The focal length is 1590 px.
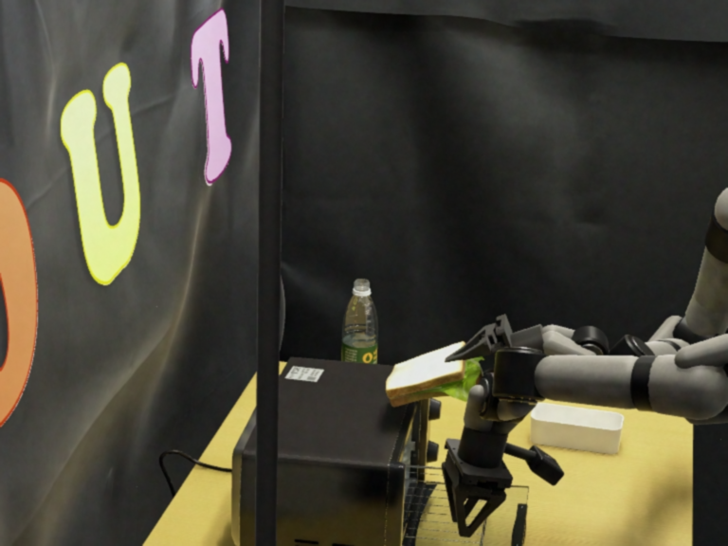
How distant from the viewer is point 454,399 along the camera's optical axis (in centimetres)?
288.4

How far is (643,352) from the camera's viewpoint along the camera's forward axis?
2.23 meters

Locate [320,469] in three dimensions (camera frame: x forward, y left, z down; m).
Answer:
(2.204, 0.060, 0.273)

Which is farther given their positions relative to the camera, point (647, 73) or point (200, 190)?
point (647, 73)

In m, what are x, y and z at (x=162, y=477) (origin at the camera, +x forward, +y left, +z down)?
(2.872, 0.364, 0.369)

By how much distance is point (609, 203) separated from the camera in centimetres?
324.4

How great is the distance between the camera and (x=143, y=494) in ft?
9.13

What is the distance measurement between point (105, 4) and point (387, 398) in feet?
2.36

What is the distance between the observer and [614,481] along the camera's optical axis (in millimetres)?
2606

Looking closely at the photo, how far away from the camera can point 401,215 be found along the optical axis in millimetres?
3339

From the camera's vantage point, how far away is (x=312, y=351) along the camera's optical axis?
3484mm

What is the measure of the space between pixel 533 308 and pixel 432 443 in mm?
911

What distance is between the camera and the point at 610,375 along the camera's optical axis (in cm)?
180.8

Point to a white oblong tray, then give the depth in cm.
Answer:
(543, 428), 270.5 cm

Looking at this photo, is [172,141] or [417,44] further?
[417,44]

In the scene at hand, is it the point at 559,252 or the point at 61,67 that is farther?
the point at 559,252

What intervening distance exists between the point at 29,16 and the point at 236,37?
1069 millimetres

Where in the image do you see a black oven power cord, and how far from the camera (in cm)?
(193,460), 259.6 cm

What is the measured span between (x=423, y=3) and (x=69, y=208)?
1130mm

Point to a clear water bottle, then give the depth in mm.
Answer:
(364, 323), 2786 mm
